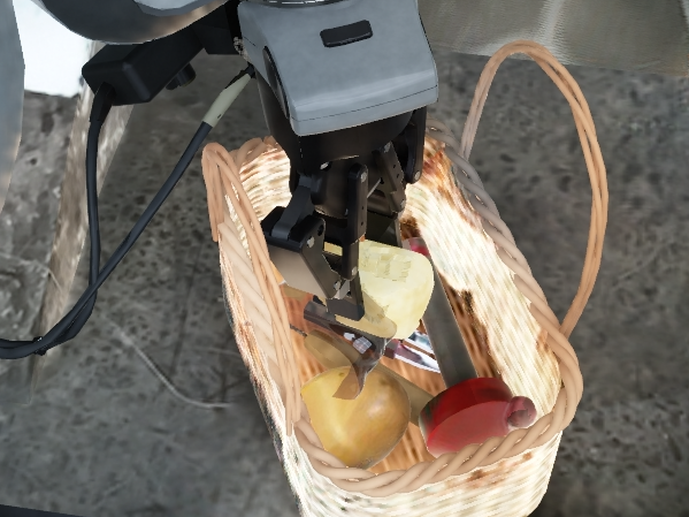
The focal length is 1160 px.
Q: Check if the spot at <312, 343> is closer to camera than the spot at <526, 453>. Write 1 for yes and 0 for no.
A: 0
Q: How much farther from the viewer is the spot at <375, 273> than the spot at <145, 84> in mm? Just the number.
A: 111
Q: distance camera the spot at <332, 91>
Measure in mm. Just the number.
A: 472
Q: What's the camera's distance to the spot at <353, 128> in mm? Just the number.
A: 545
Q: From the spot at <145, 84>, how far is the spot at <312, 343> in mm? Just the number.
A: 228
Q: Using depth, how far is the spot at <353, 128> from the spot at <375, 273> in mm? Just the number.
A: 128
Q: The spot at <273, 24> is how far from the camera in mm? Just the number.
A: 490
